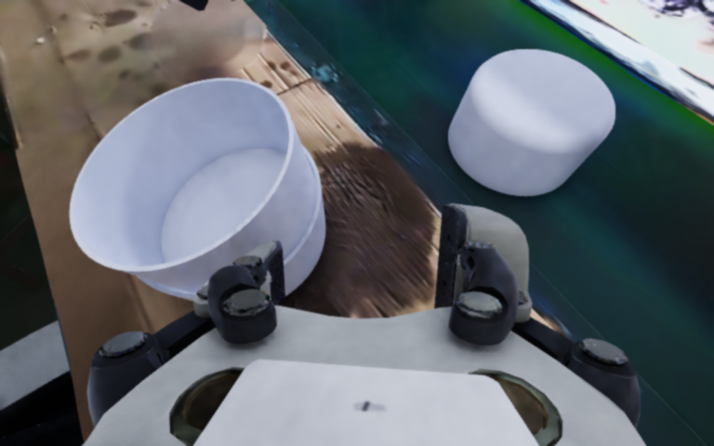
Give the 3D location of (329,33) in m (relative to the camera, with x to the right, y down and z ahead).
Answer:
(-0.044, -0.307, 0.503)

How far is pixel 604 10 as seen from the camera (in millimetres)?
529

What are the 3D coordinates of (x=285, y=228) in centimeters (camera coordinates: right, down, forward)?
(-4.9, 0.4, 21.3)

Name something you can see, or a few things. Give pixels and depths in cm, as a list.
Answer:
- white bowl (228, 166): 31.1 cm

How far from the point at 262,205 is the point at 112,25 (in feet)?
1.81

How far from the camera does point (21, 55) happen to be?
47.8 cm

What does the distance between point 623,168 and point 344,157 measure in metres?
0.35

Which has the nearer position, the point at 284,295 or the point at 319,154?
the point at 284,295

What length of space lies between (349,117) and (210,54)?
0.24 m

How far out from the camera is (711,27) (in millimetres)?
511

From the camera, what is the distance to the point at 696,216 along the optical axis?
360 millimetres

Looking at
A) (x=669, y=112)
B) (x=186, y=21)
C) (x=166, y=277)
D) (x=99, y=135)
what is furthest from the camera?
(x=186, y=21)

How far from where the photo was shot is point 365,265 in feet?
1.04

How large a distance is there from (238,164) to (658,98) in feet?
1.92

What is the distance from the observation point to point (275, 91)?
0.42m

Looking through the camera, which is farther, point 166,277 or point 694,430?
point 694,430

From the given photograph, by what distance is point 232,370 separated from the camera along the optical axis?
48mm

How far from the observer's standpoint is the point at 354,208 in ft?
1.13
